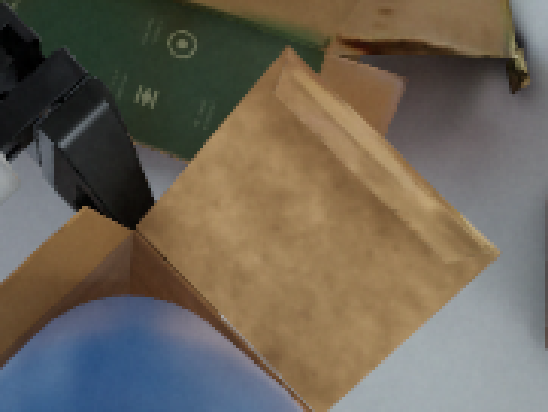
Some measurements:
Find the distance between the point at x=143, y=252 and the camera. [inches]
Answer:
12.5 inches
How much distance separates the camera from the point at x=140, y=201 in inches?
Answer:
13.2 inches
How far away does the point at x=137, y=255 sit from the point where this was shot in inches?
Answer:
12.9 inches
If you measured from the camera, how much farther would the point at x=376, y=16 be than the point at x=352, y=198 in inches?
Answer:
9.6 inches
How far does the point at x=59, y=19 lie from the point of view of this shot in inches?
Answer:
19.4 inches
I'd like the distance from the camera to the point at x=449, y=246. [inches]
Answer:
10.4 inches
